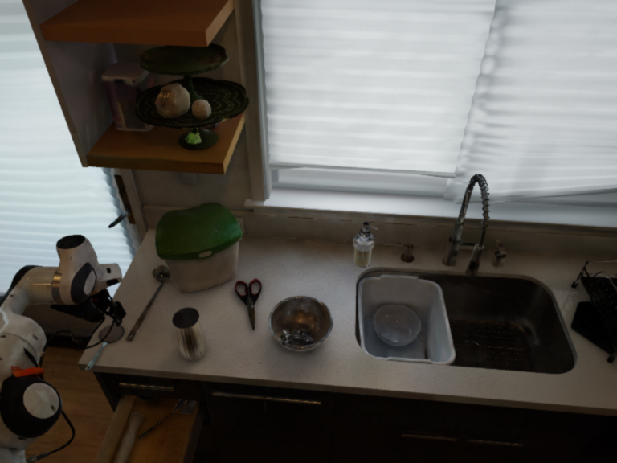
Between the tall silver steel cup at (195, 333) and the bowl at (393, 322), how much farther out is the latter (feet)?
About 1.4ft.

distance from camera to the dish rack at (590, 316) (feet)?
About 5.1ft.

is point (532, 432) closer than 2.2ft to the camera
No.

